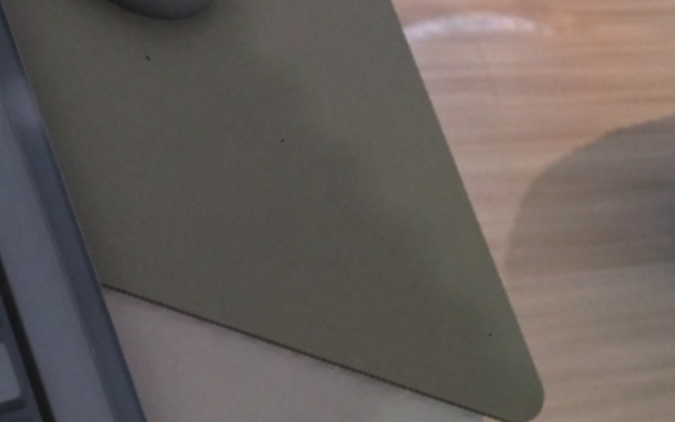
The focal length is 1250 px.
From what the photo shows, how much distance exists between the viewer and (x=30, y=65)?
32.4 centimetres

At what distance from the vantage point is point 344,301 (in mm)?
332

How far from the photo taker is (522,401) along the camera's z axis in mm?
341

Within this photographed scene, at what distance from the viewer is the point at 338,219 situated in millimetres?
341

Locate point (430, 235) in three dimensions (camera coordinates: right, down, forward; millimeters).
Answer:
(25, 6, 351)

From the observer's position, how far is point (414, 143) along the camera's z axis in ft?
1.185

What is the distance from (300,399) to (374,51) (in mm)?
108

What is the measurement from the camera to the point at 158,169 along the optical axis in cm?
32.6

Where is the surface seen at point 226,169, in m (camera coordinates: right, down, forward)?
(-0.030, -0.011, 0.334)

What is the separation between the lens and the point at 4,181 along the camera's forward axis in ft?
0.966

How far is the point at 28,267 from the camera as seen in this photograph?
0.288 metres

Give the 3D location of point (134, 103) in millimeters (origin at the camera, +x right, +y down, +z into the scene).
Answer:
(-54, -29, 331)

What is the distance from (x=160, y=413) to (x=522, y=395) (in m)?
0.098

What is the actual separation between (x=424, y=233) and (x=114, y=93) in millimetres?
93

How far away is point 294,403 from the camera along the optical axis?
0.318 meters
